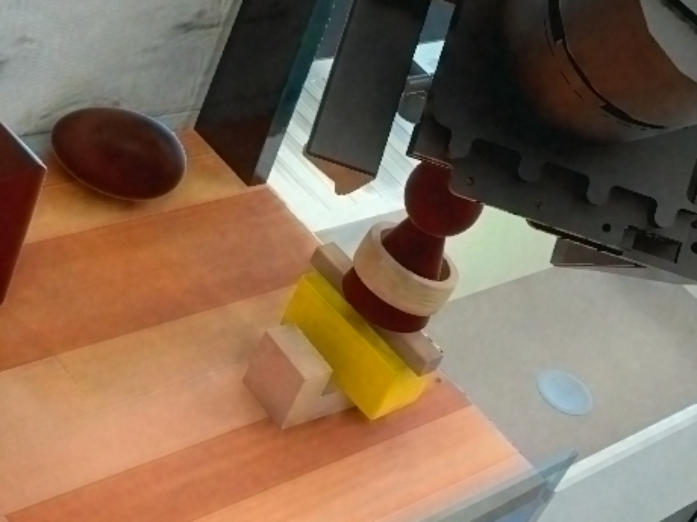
Is the wooden bar at (423, 350) less than 100 cm from the camera? True or false?
True
How far back from the lens is the dark brown egg at (105, 139)?
Roughly 67.6 cm
From where the camera is, is the cream wooden ring at (379, 273) the more distant one compared to the point at (523, 59)? True or false?
True
Depth of the point at (617, 159) from the viewer?
Roughly 41.8 cm
